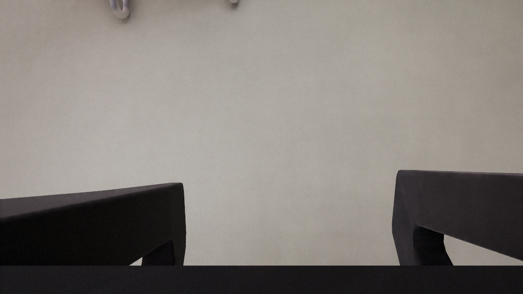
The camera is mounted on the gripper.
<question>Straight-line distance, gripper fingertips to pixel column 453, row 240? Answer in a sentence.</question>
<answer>From the end effector fingertips to pixel column 453, row 240 it is 11.3 centimeters.</answer>
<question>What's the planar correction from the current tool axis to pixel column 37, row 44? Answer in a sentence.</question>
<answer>To aim the arm at pixel column 37, row 44, jog it 11.8 centimeters left and 1.0 centimeters up.</answer>
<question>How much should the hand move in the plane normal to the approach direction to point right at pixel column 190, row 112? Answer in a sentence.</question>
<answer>In the gripper's own frame, pointing the fingers straight at pixel column 190, row 112 calls for a shift of 3.8 centimeters left and 1.5 centimeters down.</answer>
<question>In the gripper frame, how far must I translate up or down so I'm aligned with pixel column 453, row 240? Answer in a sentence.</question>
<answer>In the gripper frame, the vertical correction needed to align with pixel column 453, row 240 is 5.1 centimeters down.</answer>
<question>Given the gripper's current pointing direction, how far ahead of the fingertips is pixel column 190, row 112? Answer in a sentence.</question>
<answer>Along the gripper's pointing direction, pixel column 190, row 112 lies ahead of the fingertips by 12.6 centimeters.</answer>
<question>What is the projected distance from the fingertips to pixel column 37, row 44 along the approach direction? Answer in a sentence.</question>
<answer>Along the tool axis, pixel column 37, row 44 sits beyond the tool tip by 16.4 centimeters.</answer>
